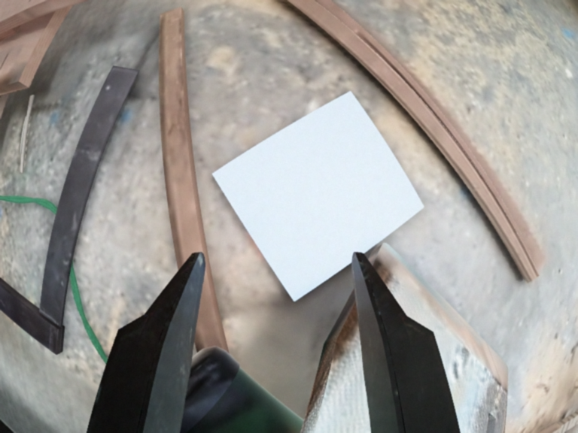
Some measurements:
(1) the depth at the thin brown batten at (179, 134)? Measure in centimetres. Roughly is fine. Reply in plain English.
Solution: The thin brown batten at (179, 134) has a depth from the camera of 23cm.
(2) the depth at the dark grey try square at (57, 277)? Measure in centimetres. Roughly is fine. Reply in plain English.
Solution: The dark grey try square at (57, 277) has a depth from the camera of 23cm.
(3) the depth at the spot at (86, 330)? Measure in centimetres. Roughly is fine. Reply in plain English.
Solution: The spot at (86, 330) has a depth from the camera of 23cm.
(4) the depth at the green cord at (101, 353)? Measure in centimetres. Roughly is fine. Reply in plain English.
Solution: The green cord at (101, 353) has a depth from the camera of 23cm.
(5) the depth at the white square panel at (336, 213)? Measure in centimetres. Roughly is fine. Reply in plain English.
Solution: The white square panel at (336, 213) has a depth from the camera of 23cm.
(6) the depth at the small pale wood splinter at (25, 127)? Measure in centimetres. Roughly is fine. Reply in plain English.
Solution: The small pale wood splinter at (25, 127) has a depth from the camera of 23cm.
